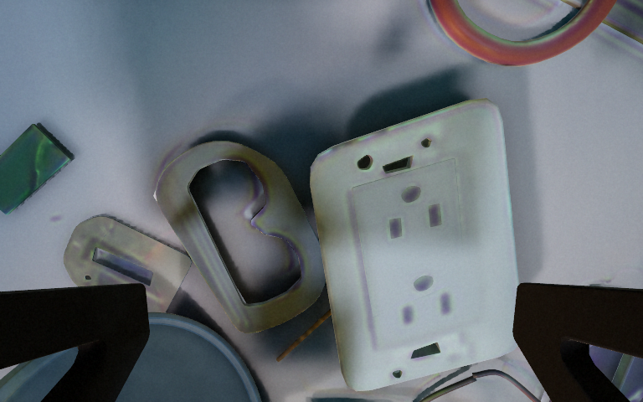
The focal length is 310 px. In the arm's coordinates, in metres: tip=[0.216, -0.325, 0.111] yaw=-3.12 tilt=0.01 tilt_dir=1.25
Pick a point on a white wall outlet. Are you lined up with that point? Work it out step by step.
White wall outlet: at (403, 320)
Going straight down, the gripper lands at: (328, 243)
Gap right in the picture ≈ 0.033 m
Gap up in the picture ≈ -0.034 m
Picture right, in the arm's axes = (cos(yaw), sin(yaw)) = (cos(-3.12), sin(-3.12)) = (-1.000, -0.022)
Picture up, in the arm's axes = (-sin(yaw), cos(yaw)) = (0.022, -1.000)
Move = gap right * picture right + gap up * picture up = 0.033 * (-1.000, -0.022) + (-0.034) * (0.022, -1.000) = (-0.034, 0.033) m
New position = tip + move = (0.216, -0.325) + (-0.034, 0.033) = (0.182, -0.292) m
Length of the move = sqrt((-0.034)^2 + 0.033^2) = 0.047 m
Lined up (within 0.02 m)? 0.047 >= 0.02, so no
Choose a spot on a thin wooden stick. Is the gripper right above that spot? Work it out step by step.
Thin wooden stick: at (305, 336)
Going straight down, the gripper lands at: (328, 243)
Gap right in the picture ≈ -0.010 m
Gap up in the picture ≈ -0.057 m
Picture right, in the arm's axes = (cos(yaw), sin(yaw)) = (cos(-3.12), sin(-3.12)) = (-1.000, -0.022)
Picture up, in the arm's axes = (-sin(yaw), cos(yaw)) = (0.022, -1.000)
Move = gap right * picture right + gap up * picture up = -0.010 * (-1.000, -0.022) + (-0.057) * (0.022, -1.000) = (0.009, 0.057) m
New position = tip + move = (0.216, -0.325) + (0.009, 0.057) = (0.225, -0.268) m
Length of the move = sqrt(0.009^2 + 0.057^2) = 0.058 m
Lined up (within 0.02 m)? 0.058 >= 0.02, so no
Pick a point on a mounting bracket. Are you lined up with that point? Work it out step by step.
Mounting bracket: at (167, 264)
Going straight down, the gripper lands at: (328, 243)
Gap right in the picture ≈ -0.078 m
Gap up in the picture ≈ -0.018 m
Picture right, in the arm's axes = (cos(yaw), sin(yaw)) = (cos(-3.12), sin(-3.12)) = (-1.000, -0.022)
Picture up, in the arm's axes = (-sin(yaw), cos(yaw)) = (0.022, -1.000)
Move = gap right * picture right + gap up * picture up = -0.078 * (-1.000, -0.022) + (-0.018) * (0.022, -1.000) = (0.078, 0.020) m
New position = tip + move = (0.216, -0.325) + (0.078, 0.020) = (0.294, -0.305) m
Length of the move = sqrt(0.078^2 + 0.020^2) = 0.081 m
Lined up (within 0.02 m)? 0.081 >= 0.02, so no
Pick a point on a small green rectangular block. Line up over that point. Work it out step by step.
Small green rectangular block: at (39, 164)
Going straight down, the gripper lands at: (328, 243)
Gap right in the picture ≈ -0.133 m
Gap up in the picture ≈ 0.031 m
Picture right, in the arm's axes = (cos(yaw), sin(yaw)) = (cos(-3.12), sin(-3.12)) = (-1.000, -0.022)
Picture up, in the arm's axes = (-sin(yaw), cos(yaw)) = (0.022, -1.000)
Move = gap right * picture right + gap up * picture up = -0.133 * (-1.000, -0.022) + 0.031 * (0.022, -1.000) = (0.134, -0.028) m
New position = tip + move = (0.216, -0.325) + (0.134, -0.028) = (0.350, -0.353) m
Length of the move = sqrt(0.134^2 + (-0.028)^2) = 0.137 m
Lined up already (within 0.02 m)? 0.137 >= 0.02, so no
